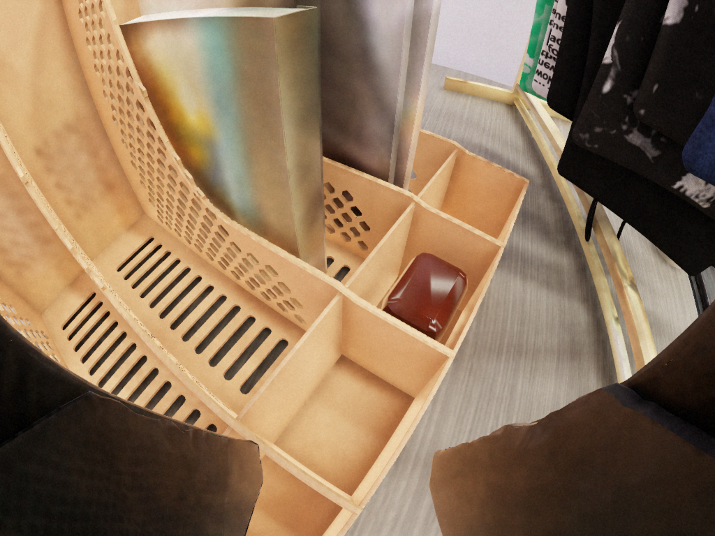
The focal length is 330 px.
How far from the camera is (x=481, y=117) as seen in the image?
0.46m

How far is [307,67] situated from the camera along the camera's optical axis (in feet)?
0.37

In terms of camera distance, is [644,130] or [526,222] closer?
[644,130]

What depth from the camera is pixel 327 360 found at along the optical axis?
20.1 centimetres

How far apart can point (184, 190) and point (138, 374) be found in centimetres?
14.1

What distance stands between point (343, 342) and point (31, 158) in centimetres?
28.5

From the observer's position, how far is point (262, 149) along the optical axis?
0.455 feet

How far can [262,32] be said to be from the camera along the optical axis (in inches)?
3.63

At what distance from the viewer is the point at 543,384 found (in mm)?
222

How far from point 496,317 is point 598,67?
0.728ft

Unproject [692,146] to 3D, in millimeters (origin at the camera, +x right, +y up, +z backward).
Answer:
(130, 47, -76)

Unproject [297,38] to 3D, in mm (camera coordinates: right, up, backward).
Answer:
(-22, 83, -100)

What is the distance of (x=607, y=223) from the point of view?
0.878 ft

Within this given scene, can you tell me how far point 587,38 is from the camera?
0.17 meters

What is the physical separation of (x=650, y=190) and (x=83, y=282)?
52.9 centimetres

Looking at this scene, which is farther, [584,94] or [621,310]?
[621,310]

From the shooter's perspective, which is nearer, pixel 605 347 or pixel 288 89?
pixel 288 89
